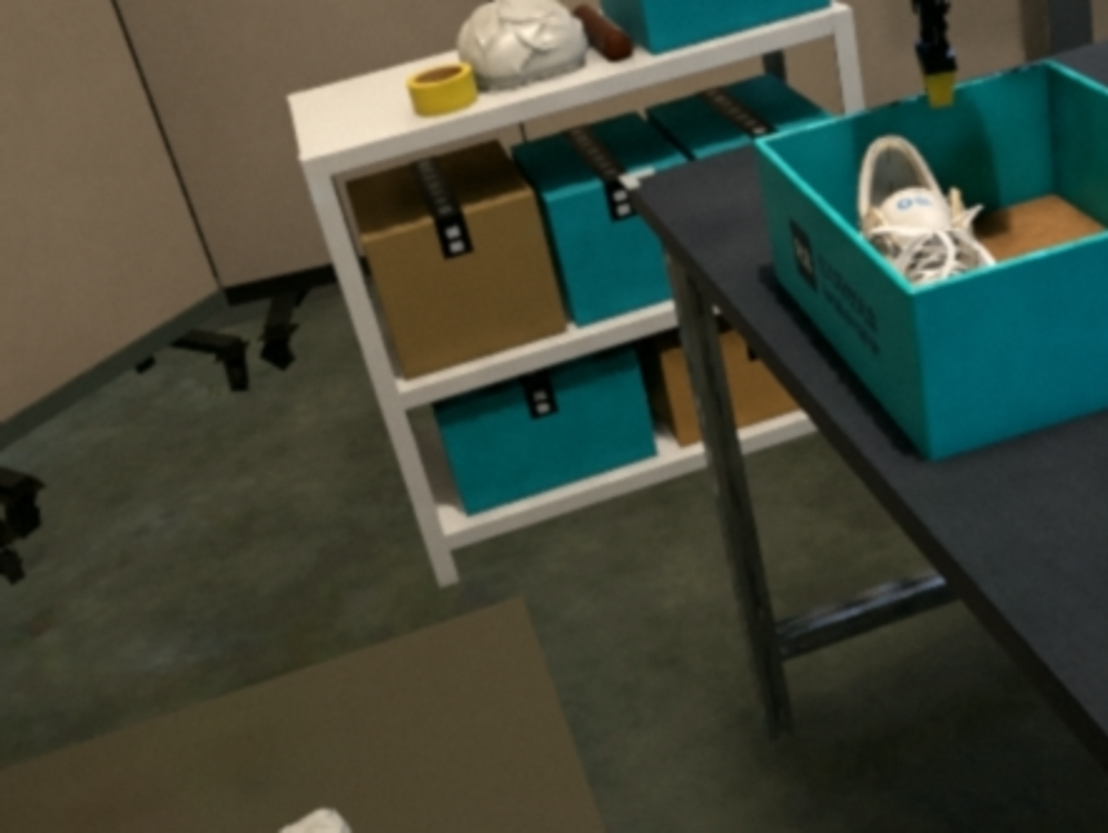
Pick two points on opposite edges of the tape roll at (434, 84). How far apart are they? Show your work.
Actual size ≈ 10.0 cm
Opposite edges: (411, 99), (473, 81)
Size in pixels = √((473 - 411)² + (99 - 81)²) = 65 px
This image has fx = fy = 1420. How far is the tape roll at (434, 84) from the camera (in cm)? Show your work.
Distance = focal length · actual size / size in pixels = 1420 · 10.0 / 65 = 218.5 cm
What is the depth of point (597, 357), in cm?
246.2
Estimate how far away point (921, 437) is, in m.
1.053
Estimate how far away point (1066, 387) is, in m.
1.049
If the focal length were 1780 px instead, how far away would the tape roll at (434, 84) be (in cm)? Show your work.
Distance = focal length · actual size / size in pixels = 1780 · 10.0 / 65 = 273.8 cm
